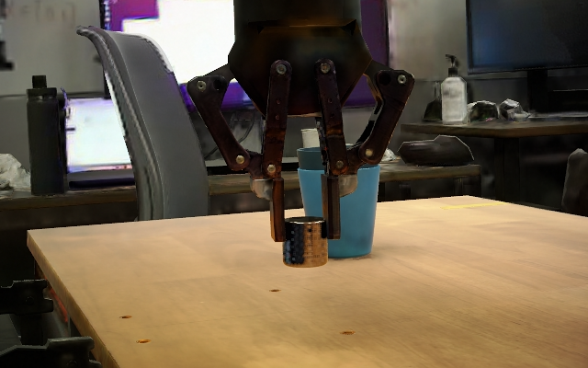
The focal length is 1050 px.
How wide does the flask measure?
Just about 0.07 m.

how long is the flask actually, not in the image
0.27 m, roughly.

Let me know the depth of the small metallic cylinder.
0.62 m, roughly.

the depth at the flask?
It's 2.32 m away.

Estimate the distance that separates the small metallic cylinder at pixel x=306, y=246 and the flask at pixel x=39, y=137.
roughly 1.80 m

